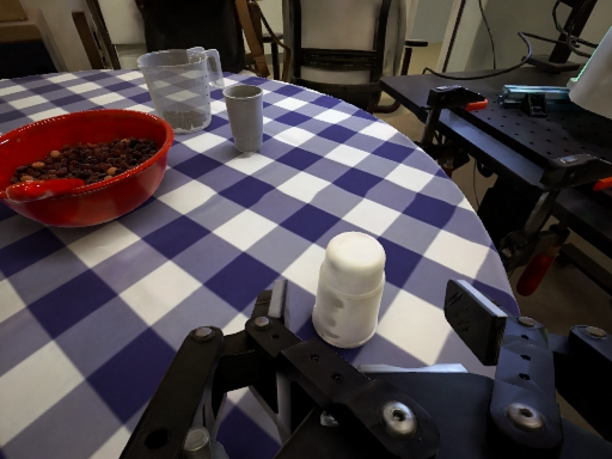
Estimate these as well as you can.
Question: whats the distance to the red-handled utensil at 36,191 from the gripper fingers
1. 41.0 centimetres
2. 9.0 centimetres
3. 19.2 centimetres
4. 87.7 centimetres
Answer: 3

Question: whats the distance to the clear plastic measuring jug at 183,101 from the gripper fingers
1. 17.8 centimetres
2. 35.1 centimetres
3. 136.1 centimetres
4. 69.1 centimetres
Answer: 2

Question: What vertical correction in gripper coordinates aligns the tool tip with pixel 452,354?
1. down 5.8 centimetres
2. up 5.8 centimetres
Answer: 1

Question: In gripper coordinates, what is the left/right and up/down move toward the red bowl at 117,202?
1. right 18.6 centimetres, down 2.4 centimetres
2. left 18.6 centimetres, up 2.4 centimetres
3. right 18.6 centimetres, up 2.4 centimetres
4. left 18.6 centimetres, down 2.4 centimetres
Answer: 2

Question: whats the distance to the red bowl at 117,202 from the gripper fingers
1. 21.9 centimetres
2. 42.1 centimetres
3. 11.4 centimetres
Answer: 1

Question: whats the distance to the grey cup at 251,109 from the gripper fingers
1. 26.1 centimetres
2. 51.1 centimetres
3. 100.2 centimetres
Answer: 1

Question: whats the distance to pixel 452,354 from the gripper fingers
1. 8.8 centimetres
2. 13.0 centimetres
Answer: 1

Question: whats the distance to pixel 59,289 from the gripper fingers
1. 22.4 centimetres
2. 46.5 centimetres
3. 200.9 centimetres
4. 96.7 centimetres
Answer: 1

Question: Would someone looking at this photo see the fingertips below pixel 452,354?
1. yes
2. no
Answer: 2

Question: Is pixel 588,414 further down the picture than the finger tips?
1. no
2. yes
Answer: 2

